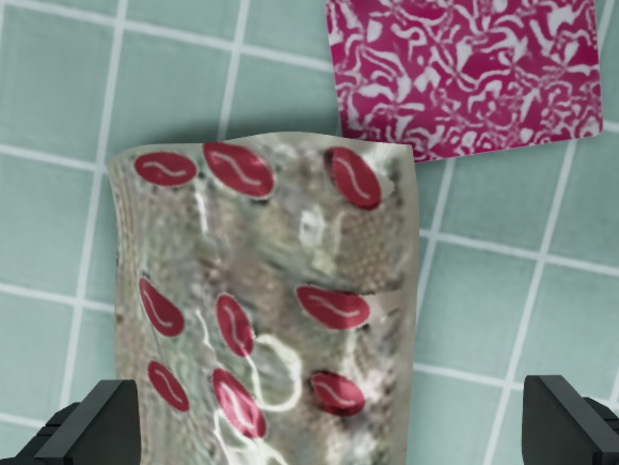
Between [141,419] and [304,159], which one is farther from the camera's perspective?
[141,419]

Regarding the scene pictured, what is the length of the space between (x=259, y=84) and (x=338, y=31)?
31mm

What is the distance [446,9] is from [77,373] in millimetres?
177

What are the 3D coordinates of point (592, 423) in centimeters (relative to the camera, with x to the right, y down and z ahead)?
(5.1, 3.4, 11.6)

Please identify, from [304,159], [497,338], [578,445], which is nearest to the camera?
[578,445]

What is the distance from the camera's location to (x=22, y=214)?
225mm

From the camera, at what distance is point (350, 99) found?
217mm

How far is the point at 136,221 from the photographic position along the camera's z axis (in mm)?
201

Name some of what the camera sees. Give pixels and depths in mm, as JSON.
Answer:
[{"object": "pink playing card", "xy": [400, 50], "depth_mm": 215}]

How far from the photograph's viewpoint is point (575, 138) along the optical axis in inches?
8.63

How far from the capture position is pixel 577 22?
0.213 metres

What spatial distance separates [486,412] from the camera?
23.7 centimetres

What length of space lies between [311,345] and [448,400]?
7.4cm

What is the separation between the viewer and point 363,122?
21.8 cm

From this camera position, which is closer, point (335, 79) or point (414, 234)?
point (414, 234)

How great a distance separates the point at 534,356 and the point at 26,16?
8.15 inches

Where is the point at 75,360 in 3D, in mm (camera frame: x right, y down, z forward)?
(-83, 45, 233)

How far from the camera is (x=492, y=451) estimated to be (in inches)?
9.43
